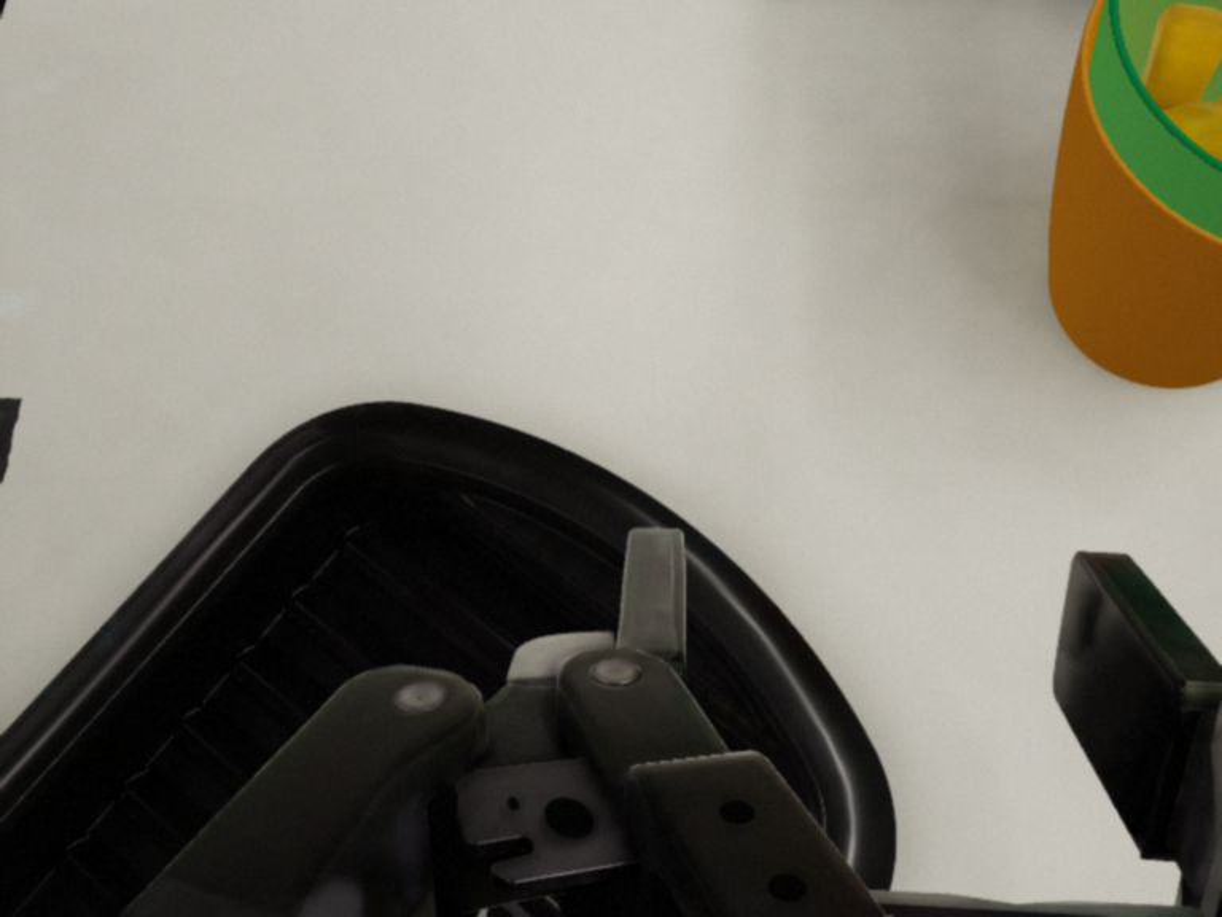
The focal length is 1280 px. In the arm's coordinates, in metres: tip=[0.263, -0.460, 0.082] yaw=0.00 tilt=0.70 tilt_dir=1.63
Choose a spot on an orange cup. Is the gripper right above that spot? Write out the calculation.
Orange cup: pixel (1138, 263)
Going straight down, the gripper lands at: (818, 701)
Error right in the picture ≈ 0.056 m
Error up in the picture ≈ 0.078 m
Picture right, in the arm's axes = (cos(yaw), sin(yaw)) = (cos(0.00), sin(0.00)) = (1.000, 0.000)
Picture up, in the arm's axes = (-sin(yaw), cos(yaw)) = (0.000, 1.000)
Move = error right × picture right + error up × picture up = 0.056 × (1.000, 0.000) + 0.078 × (0.000, 1.000) = (0.056, 0.078) m
Goal = tip + move = (0.263, -0.460) + (0.056, 0.078) = (0.319, -0.382) m
Distance to move = √(0.056² + 0.078²) = 0.096 m
Lined up (within 0.02 m)? 0.096 ≥ 0.02, so no
